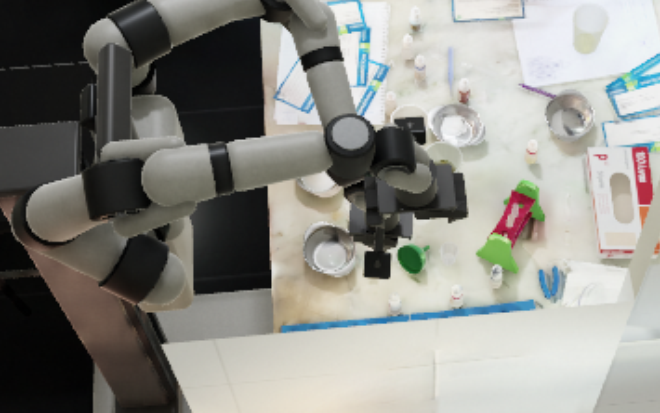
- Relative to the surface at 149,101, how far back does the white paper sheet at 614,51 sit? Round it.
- The white paper sheet at 614,51 is farther by 0.5 metres.
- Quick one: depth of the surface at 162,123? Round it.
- It's roughly 1.9 metres from the lens.
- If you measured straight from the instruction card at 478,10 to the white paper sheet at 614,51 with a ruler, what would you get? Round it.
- It's about 0.3 metres.
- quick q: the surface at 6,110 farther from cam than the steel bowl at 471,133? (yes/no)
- yes
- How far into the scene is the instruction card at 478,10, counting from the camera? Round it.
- Depth: 2.5 metres.
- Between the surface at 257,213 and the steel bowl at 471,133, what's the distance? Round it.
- The distance is about 1.0 metres.
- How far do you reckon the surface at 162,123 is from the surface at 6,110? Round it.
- Around 1.0 metres, point to point.
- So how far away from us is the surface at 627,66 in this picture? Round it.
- I'd say 2.4 metres.
